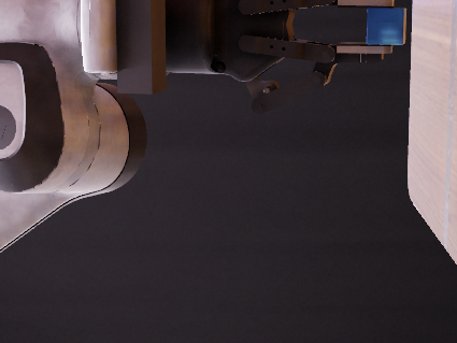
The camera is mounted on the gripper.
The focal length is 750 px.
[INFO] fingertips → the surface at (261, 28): 445mm
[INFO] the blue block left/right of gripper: right
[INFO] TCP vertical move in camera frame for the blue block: up
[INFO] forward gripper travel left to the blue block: 419mm
